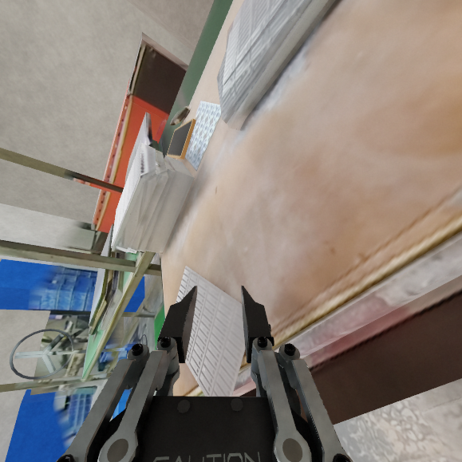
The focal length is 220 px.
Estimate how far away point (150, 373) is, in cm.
8.7
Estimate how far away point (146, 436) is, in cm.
7.2
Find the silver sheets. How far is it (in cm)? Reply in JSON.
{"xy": [266, 3], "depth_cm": 26.4}
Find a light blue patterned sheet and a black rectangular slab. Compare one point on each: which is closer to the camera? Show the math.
Light blue patterned sheet: at (198, 140), depth ≈ 45.8 cm
Black rectangular slab: at (179, 147), depth ≈ 53.0 cm
Comparison: 45.8 < 53.0
Answer: light blue patterned sheet
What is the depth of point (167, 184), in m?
0.414
